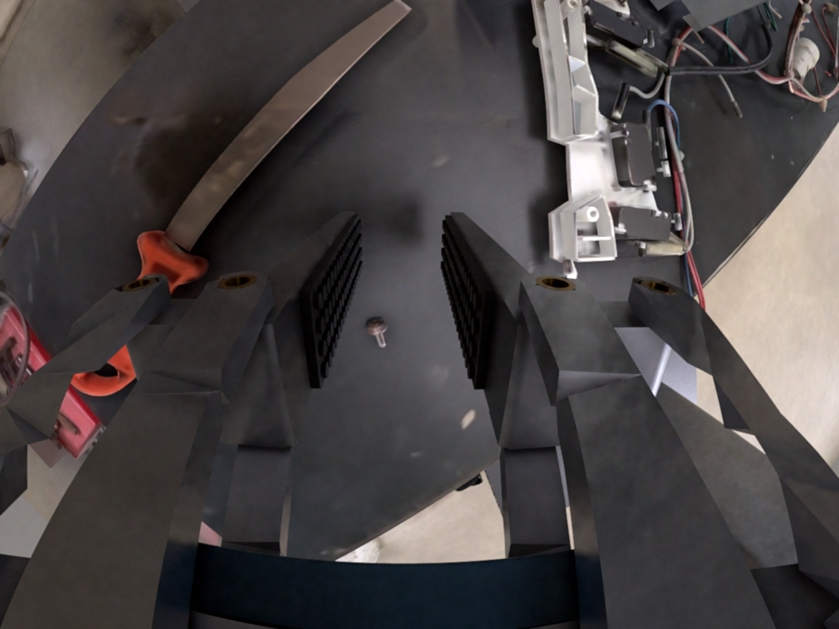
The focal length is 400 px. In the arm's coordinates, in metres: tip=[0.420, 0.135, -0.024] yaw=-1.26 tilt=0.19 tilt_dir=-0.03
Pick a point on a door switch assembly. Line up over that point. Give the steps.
Door switch assembly: at (611, 206)
Going straight down, the gripper lands at: (397, 237)
Offset right in the image ~ 0.091 m
Offset up in the image ~ 0.019 m
Image right, in the arm's axes = (cos(yaw), sin(yaw)) = (cos(-1.26), sin(-1.26)) = (0.306, -0.952)
Image up, in the arm's axes = (-sin(yaw), cos(yaw)) = (0.952, 0.306)
Move = offset right * image right + offset up * image up = 0.091 * (0.306, -0.952) + 0.019 * (0.952, 0.306) = (0.046, -0.081) m
New position = tip + move = (0.420, 0.135) + (0.046, -0.081) = (0.466, 0.054) m
Length of the move = sqrt(0.046**2 + (-0.081)**2) = 0.093 m
Lined up to begin with (within 0.02 m)? 0.093 >= 0.02, so no
